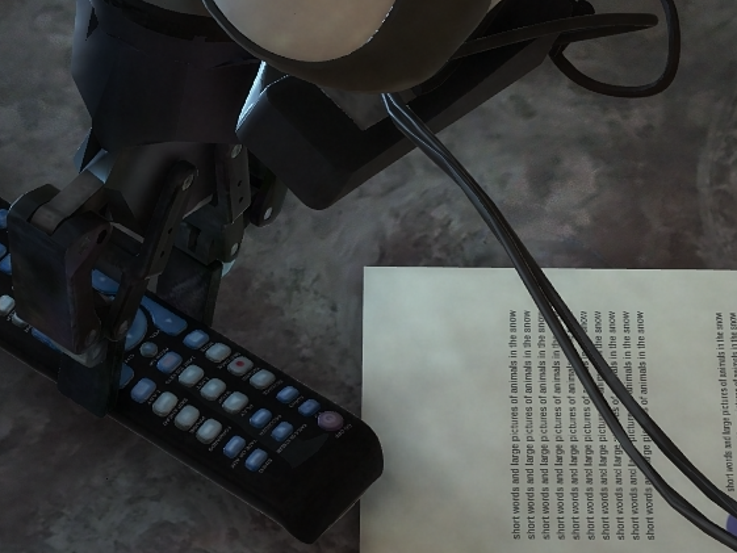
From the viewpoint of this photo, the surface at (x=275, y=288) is 1.65 m away.
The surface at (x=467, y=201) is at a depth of 1.68 m.
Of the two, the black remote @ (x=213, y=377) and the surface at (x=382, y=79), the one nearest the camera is the surface at (x=382, y=79).
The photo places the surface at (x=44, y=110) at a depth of 1.71 m.
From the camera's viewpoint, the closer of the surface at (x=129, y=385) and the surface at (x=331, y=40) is the surface at (x=331, y=40).
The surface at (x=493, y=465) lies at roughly 1.60 m from the camera.
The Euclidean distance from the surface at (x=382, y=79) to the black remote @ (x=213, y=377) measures 0.27 m.
